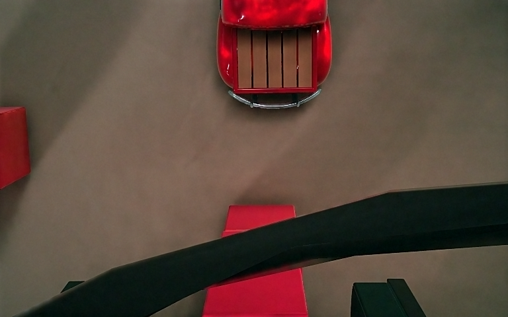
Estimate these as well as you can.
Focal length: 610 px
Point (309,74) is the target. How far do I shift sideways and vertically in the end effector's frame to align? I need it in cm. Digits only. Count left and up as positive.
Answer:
-3, +7
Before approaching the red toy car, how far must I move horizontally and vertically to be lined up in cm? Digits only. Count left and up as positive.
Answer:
-1, +7
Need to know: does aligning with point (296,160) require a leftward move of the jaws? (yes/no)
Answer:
no
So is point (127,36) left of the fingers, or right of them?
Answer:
left
